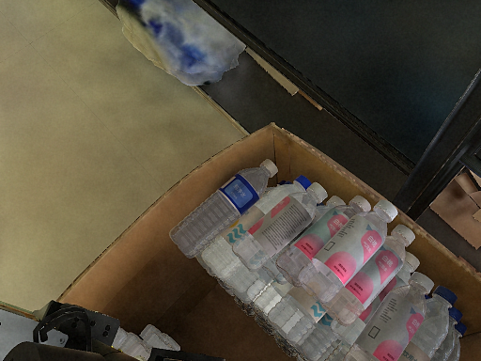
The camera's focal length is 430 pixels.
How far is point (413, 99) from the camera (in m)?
0.721
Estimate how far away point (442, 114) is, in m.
0.705
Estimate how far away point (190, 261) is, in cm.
87.7
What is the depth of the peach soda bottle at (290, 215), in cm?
67.2
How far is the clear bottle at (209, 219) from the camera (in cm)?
75.1
